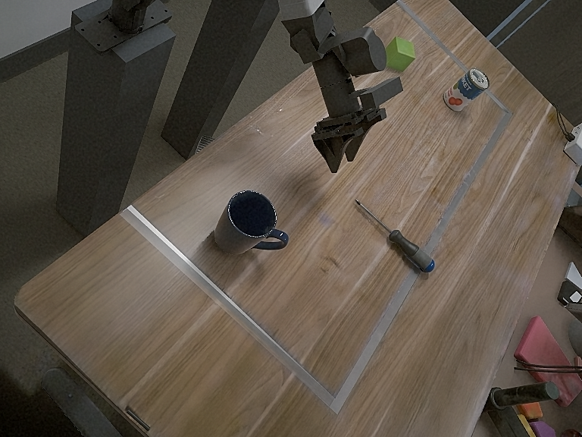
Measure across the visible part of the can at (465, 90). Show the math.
Real span ~ 6.4 cm
Opposite edges: (457, 81), (474, 99)
Span in the image = sqrt((474 - 457)**2 + (99 - 81)**2) = 25 px
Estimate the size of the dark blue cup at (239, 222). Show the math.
Real span ~ 10.2 cm
Opposite edges: (216, 225), (276, 218)
Span in the image = sqrt((276 - 216)**2 + (225 - 218)**2) = 60 px
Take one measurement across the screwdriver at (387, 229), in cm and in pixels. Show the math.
Real span ~ 21.4 cm
Opposite edges: (354, 199), (432, 270)
Span in the image = sqrt((432 - 354)**2 + (270 - 199)**2) = 105 px
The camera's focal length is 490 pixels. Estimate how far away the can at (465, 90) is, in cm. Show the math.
Depth = focal length * real span / span in the image = 490 * 6.4 / 25 = 125.4 cm
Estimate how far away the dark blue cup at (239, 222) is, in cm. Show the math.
Depth = focal length * real span / span in the image = 490 * 10.2 / 60 = 83.3 cm
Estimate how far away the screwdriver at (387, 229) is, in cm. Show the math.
Depth = focal length * real span / span in the image = 490 * 21.4 / 105 = 99.9 cm
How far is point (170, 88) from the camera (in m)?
2.059
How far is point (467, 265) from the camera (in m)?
1.096
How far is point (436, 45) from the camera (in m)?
1.415
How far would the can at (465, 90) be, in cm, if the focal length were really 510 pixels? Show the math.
Depth = focal length * real span / span in the image = 510 * 6.4 / 25 = 130.6 cm
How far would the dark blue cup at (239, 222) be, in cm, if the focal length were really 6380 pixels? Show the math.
Depth = focal length * real span / span in the image = 6380 * 10.2 / 60 = 1084.6 cm
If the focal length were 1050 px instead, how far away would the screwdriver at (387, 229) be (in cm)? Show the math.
Depth = focal length * real span / span in the image = 1050 * 21.4 / 105 = 214.0 cm
